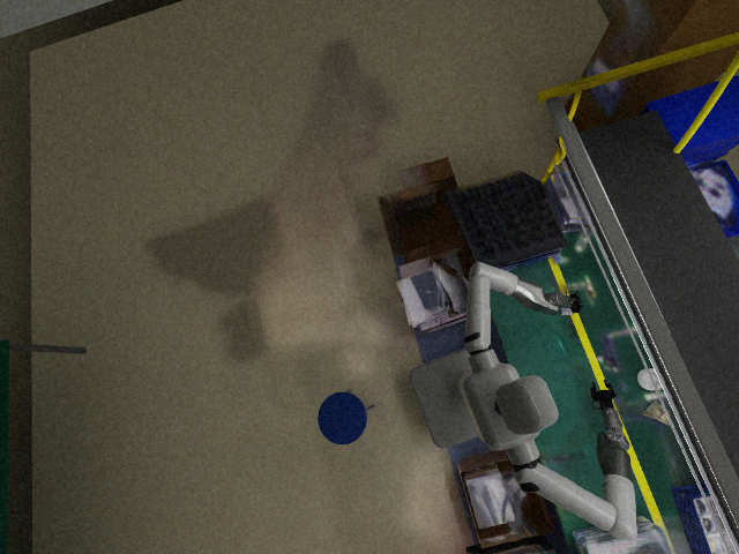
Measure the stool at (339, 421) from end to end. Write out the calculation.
True span ≈ 27.9 cm
Opposite edges: (328, 439), (356, 396)
Span in pixels = √((356 − 328)² + (439 − 396)²) = 51 px
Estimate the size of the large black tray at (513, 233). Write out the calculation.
True span ≈ 46.8 cm
Opposite edges: (459, 232), (551, 206)
Span in pixels = √((551 − 459)² + (232 − 206)²) = 96 px
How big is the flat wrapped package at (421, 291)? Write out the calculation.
True span ≈ 26.0 cm
Opposite edges: (416, 273), (430, 317)
Span in pixels = √((430 − 416)² + (317 − 273)²) = 46 px
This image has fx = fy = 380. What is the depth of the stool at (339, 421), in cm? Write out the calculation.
Distance from the camera = focal length × true span / span in pixels = 380 × 27.9 / 51 = 207.9 cm
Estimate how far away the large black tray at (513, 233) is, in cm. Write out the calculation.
Distance from the camera = focal length × true span / span in pixels = 380 × 46.8 / 96 = 185.2 cm
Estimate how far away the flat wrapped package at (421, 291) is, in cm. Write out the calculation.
Distance from the camera = focal length × true span / span in pixels = 380 × 26.0 / 46 = 214.8 cm
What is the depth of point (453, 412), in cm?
216.5
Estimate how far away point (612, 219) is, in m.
1.05
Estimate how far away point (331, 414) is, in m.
2.11
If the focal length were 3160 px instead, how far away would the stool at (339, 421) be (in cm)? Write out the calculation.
Distance from the camera = focal length × true span / span in pixels = 3160 × 27.9 / 51 = 1728.7 cm
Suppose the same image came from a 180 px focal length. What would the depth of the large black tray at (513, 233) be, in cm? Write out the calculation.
Distance from the camera = focal length × true span / span in pixels = 180 × 46.8 / 96 = 87.8 cm
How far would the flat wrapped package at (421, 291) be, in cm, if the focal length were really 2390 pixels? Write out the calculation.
Distance from the camera = focal length × true span / span in pixels = 2390 × 26.0 / 46 = 1350.9 cm
